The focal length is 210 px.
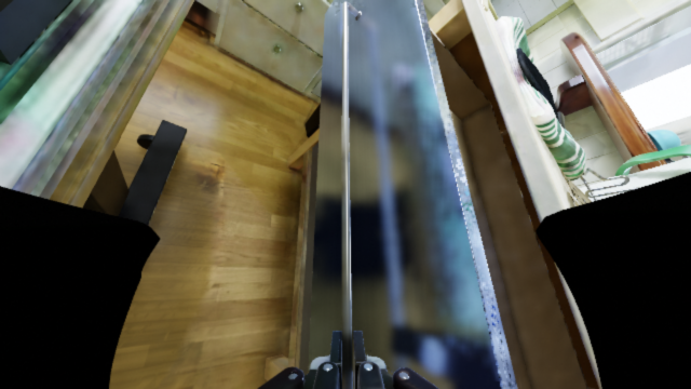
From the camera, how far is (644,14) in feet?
2.35

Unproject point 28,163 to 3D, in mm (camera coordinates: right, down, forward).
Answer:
(-151, -15, 102)

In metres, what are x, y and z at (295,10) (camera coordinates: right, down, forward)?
(-0.211, -0.775, 0.902)

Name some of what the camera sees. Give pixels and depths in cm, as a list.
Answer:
- striped green towel (572,161): 37.1 cm
- kitchen drawer (292,66): 114.3 cm
- black pot holder (530,72): 35.5 cm

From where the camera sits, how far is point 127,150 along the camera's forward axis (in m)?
0.73

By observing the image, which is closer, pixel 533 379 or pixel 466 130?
pixel 533 379

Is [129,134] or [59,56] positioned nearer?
[59,56]

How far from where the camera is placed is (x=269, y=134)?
109.8 centimetres

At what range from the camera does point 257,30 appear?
38.58 inches

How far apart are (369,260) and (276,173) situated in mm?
950

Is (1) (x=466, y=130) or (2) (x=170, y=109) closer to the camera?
(1) (x=466, y=130)

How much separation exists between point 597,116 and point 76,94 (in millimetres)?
1224

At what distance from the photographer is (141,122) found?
2.551 ft

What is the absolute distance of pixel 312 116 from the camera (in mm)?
1183

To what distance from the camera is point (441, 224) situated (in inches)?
5.95

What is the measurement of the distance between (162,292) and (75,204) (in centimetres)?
73.7

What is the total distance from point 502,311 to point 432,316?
0.50m

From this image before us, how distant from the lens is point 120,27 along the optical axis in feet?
0.46
